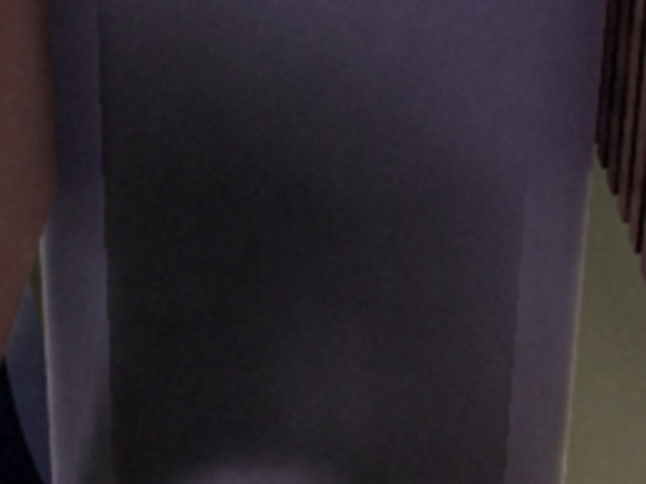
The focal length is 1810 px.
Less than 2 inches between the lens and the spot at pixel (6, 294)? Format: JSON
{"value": false}
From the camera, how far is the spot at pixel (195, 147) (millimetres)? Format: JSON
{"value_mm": 105}
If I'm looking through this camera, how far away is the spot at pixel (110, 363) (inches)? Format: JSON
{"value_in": 4.4}
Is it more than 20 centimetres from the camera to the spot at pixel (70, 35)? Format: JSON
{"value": false}
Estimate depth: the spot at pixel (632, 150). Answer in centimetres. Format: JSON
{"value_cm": 10.2}
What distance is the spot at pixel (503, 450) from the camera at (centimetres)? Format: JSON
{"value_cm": 11.3}
